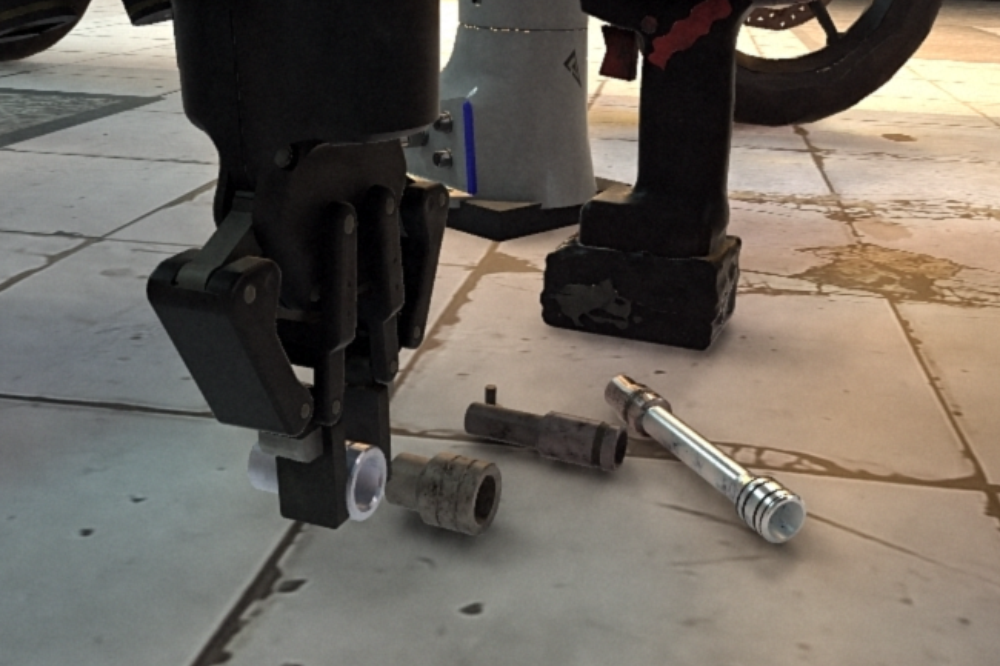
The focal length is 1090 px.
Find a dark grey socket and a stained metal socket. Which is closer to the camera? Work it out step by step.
Dark grey socket: at (562, 437), depth ≈ 50.7 cm
Stained metal socket: at (440, 502), depth ≈ 44.0 cm
Comparison: 44.0 < 50.7
Closer to the camera: stained metal socket
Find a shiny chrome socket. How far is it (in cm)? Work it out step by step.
Pixel: (360, 485)
Opposite edges: (366, 444), (366, 517)
Apparent size = 517 - 444 = 73 px
Physical size ≈ 2.6 cm
Distance = focal length · physical size / apparent size = 1090 · 2.6 / 73 = 38.8 cm
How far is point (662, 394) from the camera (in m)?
0.602
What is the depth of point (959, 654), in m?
0.390
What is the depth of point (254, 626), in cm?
39.0
